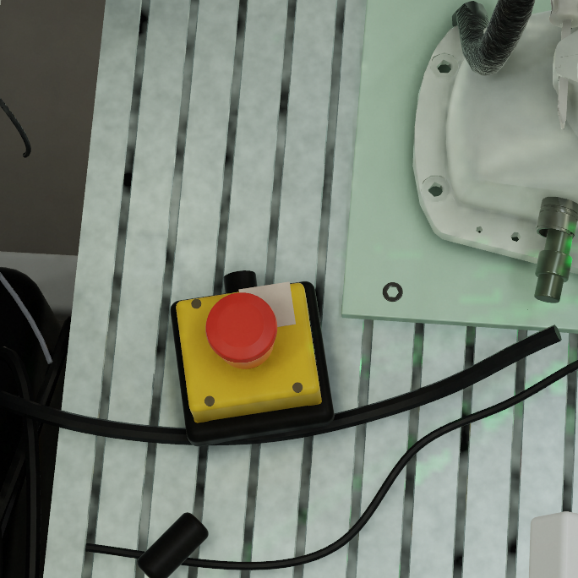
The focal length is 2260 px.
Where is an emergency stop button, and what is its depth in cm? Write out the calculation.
Pixel: (259, 377)
Edges: (237, 271), (262, 435)
Size in pixels = sqrt((262 - 237)^2 + (435 - 271)^2) = 166 px
True size ≈ 10.1 cm
Distance = focal length * true size / size in pixels = 2260 * 10.1 / 166 = 137.5 cm
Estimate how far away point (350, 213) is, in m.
1.375
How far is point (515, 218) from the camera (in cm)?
135.6
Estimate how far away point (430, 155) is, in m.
1.370
